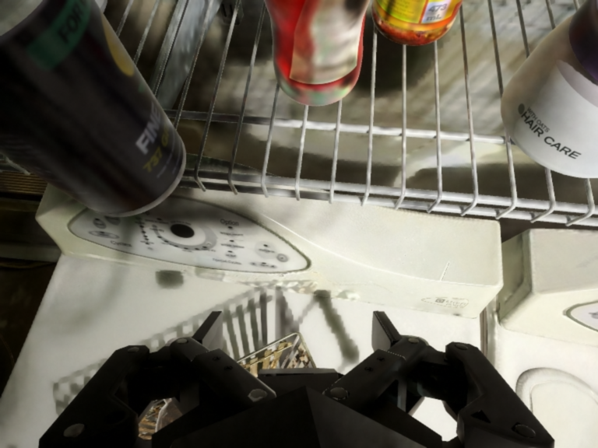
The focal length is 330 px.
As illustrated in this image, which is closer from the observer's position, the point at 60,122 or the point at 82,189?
the point at 60,122

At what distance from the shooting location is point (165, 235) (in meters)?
0.465

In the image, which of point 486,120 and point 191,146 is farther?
point 191,146

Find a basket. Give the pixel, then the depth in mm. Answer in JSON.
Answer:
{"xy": [299, 352], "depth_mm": 409}

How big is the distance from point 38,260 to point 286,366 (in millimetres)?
1494

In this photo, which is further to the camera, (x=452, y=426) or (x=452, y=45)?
(x=452, y=45)

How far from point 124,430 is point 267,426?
56mm

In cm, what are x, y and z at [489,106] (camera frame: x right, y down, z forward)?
(33.9, -21.0, 58.8)

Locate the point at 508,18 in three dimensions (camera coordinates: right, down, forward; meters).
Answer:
(0.277, -0.273, 0.437)

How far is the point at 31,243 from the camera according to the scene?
1480 millimetres

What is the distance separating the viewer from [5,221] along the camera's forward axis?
1381mm

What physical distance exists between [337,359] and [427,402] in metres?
0.135

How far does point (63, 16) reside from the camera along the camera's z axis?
126mm

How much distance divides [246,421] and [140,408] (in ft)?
0.297

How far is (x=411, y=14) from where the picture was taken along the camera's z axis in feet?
0.809

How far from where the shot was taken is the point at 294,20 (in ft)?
0.613

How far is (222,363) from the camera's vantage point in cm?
11.9

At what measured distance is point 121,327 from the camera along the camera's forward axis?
1.664ft
